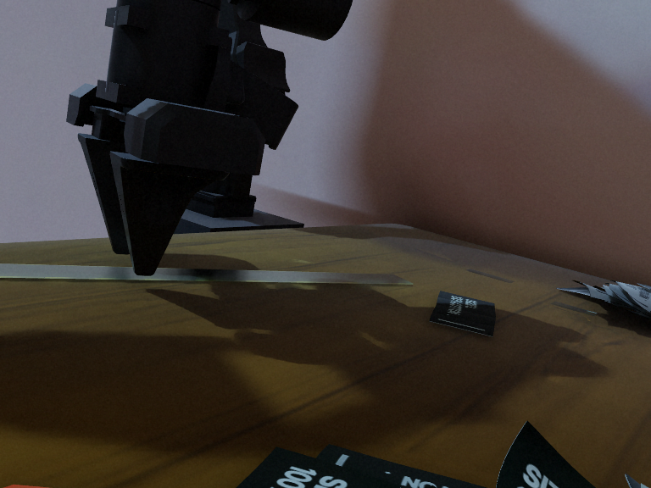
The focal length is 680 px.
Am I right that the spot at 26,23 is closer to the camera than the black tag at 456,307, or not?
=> No.
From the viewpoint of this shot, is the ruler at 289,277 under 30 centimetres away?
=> No.
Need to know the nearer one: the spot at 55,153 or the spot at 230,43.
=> The spot at 230,43.
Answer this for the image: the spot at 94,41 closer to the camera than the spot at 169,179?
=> No.
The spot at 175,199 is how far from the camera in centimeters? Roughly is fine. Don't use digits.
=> Thirty-eight centimetres.
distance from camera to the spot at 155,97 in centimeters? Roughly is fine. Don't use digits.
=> Thirty-seven centimetres.
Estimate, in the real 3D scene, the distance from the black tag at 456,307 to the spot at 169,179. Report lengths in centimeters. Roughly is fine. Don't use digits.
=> Twenty-two centimetres.
